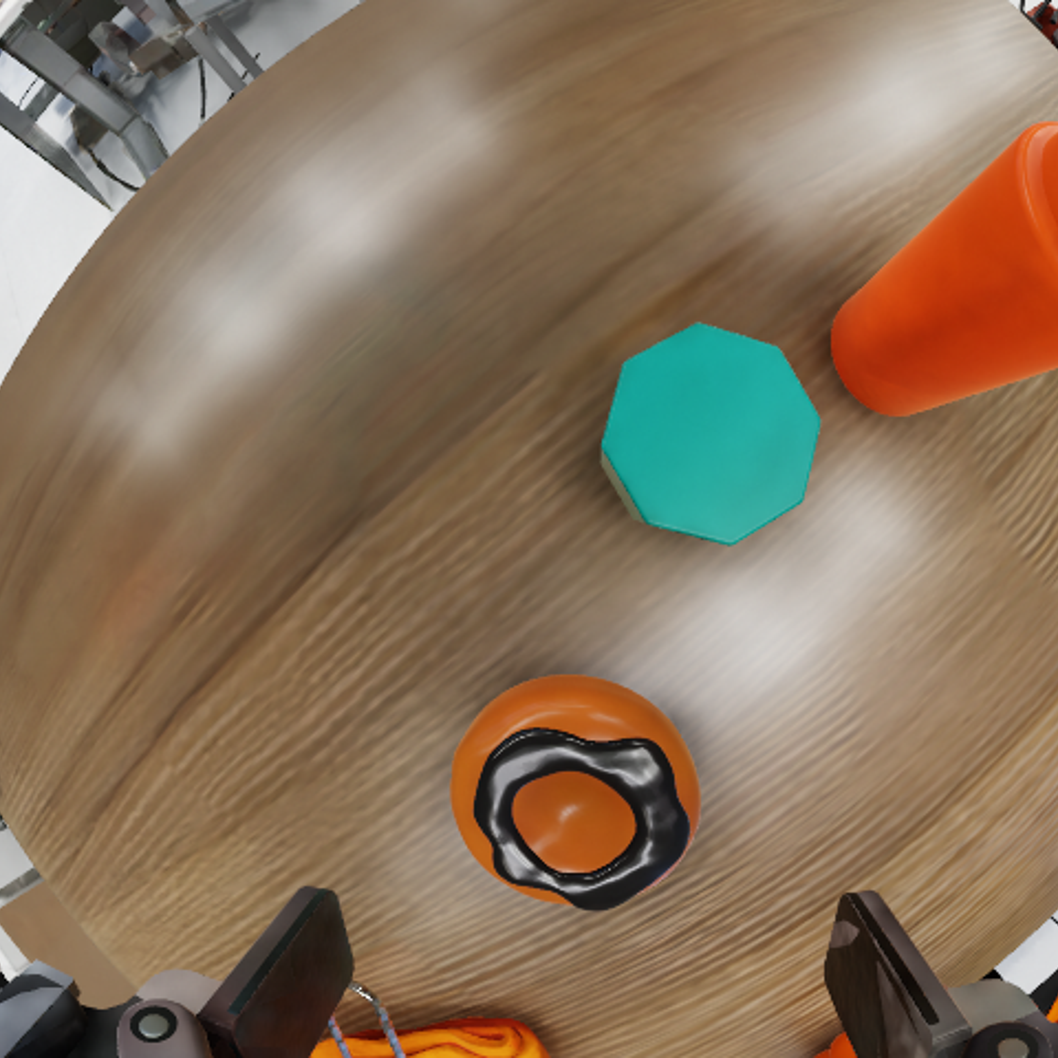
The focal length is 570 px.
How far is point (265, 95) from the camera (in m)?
0.130
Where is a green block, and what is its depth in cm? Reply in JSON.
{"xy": [706, 430], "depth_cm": 9.6}
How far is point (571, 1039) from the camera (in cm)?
14.4
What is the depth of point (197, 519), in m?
0.136
